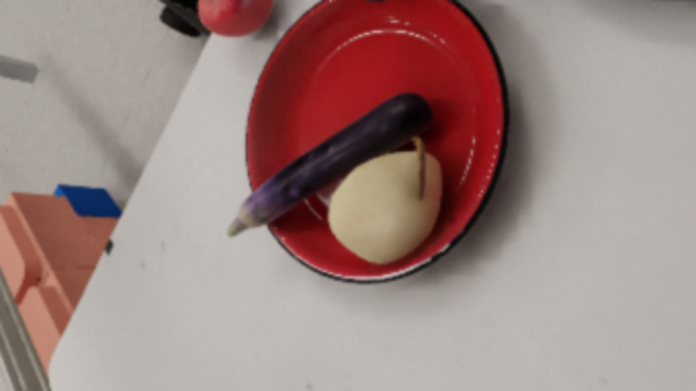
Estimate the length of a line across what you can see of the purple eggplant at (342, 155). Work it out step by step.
Actual size ≈ 20.1 cm
Endpoints: (227, 231), (427, 101)
Size in the image = √((427 − 227)² + (231 − 101)²) = 239 px
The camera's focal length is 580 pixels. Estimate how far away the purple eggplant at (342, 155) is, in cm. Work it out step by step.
Distance from the camera = focal length × actual size / size in the image = 580 × 20.1 / 239 = 48.8 cm
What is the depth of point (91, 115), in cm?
183.8
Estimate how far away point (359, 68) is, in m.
0.512
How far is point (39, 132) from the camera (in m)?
2.043
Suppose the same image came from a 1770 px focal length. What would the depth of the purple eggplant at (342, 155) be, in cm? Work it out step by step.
Distance from the camera = focal length × actual size / size in the image = 1770 × 20.1 / 239 = 148.9 cm
